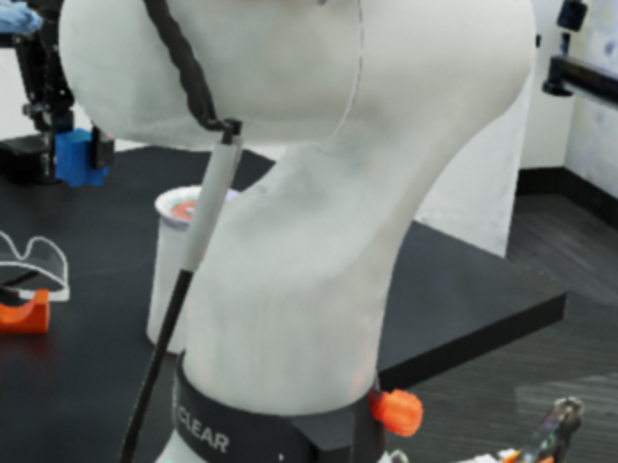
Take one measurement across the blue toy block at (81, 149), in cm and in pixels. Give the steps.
Real span ≈ 5.0 cm
Edge pixels: (81, 128), (81, 184)
Span in the image = 184 − 128 = 56 px
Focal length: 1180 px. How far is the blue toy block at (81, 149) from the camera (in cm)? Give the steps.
Depth = focal length × real span / span in the image = 1180 × 5.0 / 56 = 105.4 cm
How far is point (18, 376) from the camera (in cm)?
96.2
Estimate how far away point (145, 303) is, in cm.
110.6
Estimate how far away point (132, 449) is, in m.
0.548
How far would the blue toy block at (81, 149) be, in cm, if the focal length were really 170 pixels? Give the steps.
Depth = focal length × real span / span in the image = 170 × 5.0 / 56 = 15.2 cm
